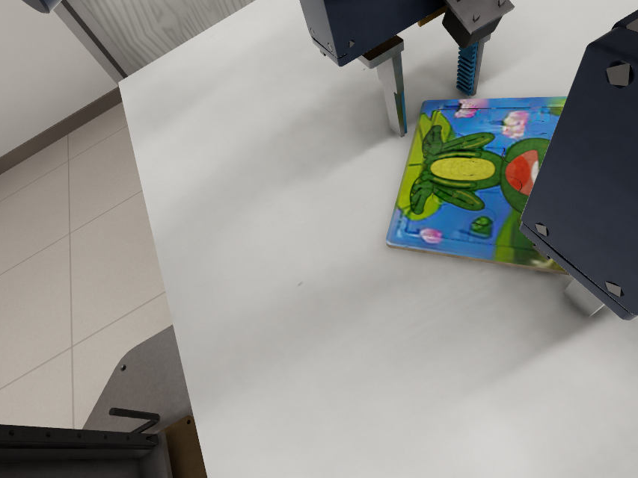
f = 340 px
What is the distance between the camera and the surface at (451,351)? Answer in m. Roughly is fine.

0.21

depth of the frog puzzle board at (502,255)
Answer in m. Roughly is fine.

0.22

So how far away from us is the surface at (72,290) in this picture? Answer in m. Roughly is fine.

1.36

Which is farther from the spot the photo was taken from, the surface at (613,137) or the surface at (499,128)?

surface at (499,128)

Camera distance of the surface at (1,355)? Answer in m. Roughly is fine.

1.29

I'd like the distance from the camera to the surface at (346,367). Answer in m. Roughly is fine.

0.22

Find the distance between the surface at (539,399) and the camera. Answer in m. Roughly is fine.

0.19

